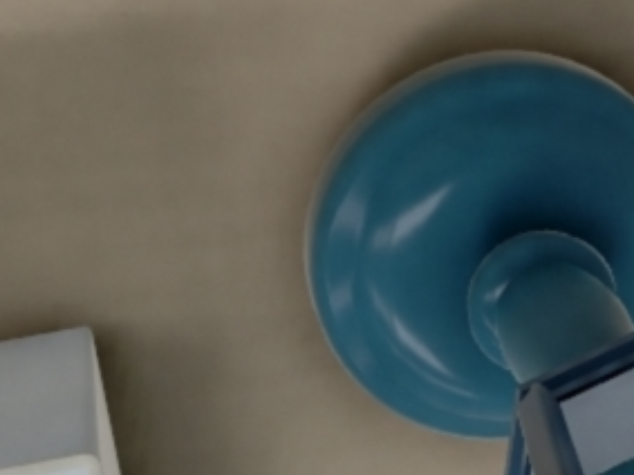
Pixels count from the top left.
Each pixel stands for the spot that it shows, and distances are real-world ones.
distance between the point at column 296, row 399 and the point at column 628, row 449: 0.150 m
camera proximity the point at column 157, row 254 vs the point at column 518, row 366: the point at column 518, row 366
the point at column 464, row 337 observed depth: 0.314 m
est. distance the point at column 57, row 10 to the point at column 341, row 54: 0.055 m
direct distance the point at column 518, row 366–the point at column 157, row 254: 0.083 m
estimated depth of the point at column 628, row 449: 0.198 m
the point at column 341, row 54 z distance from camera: 0.320 m
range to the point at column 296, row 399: 0.342 m
